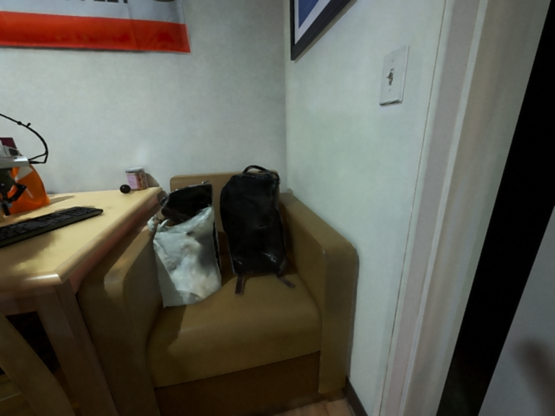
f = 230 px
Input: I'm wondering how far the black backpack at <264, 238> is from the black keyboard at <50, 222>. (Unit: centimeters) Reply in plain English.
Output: The distance of the black keyboard at <50, 222> from the black backpack at <264, 238> is about 71.9cm.
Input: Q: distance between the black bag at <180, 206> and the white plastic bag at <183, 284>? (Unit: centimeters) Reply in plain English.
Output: Between the black bag at <180, 206> and the white plastic bag at <183, 284>, the distance is 28.3cm.
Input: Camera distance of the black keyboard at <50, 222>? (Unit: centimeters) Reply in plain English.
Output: Seen from the camera, the black keyboard at <50, 222> lies at a depth of 72.3cm.
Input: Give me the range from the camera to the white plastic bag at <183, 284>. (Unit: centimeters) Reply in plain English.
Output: The white plastic bag at <183, 284> has a depth from the camera of 79.9cm.
